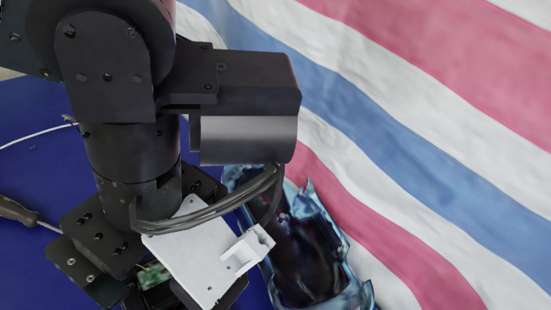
<question>What's the z-distance of the screwdriver near <12, 210> from the camera? Reply in plain English.</question>
<answer>From the lens, the screwdriver near <12, 210> is about 44.0cm away.</answer>
<question>What's the z-distance of point <344, 183> from the camera? Reply in plain English.</question>
<answer>From the lens, point <344, 183> is about 45.4cm away.</answer>
<question>What's the z-distance of point <191, 265> from the camera? Reply in plain English.</question>
<answer>From the lens, point <191, 265> is about 24.9cm away.</answer>
<question>What's the z-distance of point <322, 29> from the camera? Reply in plain English.</question>
<answer>From the lens, point <322, 29> is about 37.5cm away.</answer>
<question>What's the z-distance of point <405, 18> from the camera? Reply in plain English.</question>
<answer>From the lens, point <405, 18> is about 31.2cm away.</answer>
<question>What's the z-distance of point <42, 84> from the camera? Reply in plain English.</question>
<answer>From the lens, point <42, 84> is about 62.0cm away.</answer>
<question>Can you measure point <344, 183> to the screwdriver near <12, 210>? Reply in plain English.</question>
<answer>The estimated distance from the screwdriver near <12, 210> to point <344, 183> is 40.2cm.</answer>
